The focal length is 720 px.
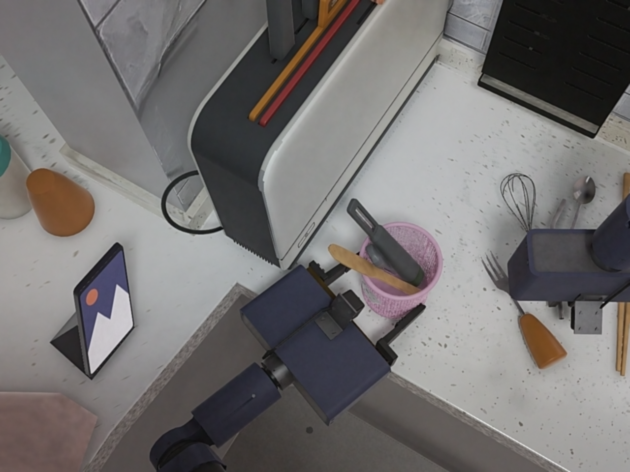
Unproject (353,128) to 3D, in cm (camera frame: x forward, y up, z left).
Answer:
(76.5, 11.4, -4.0)

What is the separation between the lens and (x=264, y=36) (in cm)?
65.0

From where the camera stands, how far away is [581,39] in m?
0.726

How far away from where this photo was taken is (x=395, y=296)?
2.408 feet

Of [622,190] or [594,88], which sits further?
[622,190]

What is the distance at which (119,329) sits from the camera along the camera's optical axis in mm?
801

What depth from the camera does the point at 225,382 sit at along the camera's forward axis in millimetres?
1277

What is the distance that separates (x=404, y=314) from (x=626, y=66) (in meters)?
0.343

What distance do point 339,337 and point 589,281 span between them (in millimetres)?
251

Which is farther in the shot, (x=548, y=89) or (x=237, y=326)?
(x=237, y=326)

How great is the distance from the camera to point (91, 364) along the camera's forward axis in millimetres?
791

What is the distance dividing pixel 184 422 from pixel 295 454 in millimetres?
232

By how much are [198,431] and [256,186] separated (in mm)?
259

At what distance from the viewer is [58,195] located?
0.815m

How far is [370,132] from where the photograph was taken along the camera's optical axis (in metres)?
0.843

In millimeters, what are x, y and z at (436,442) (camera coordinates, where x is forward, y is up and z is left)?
(1249, -356, -209)
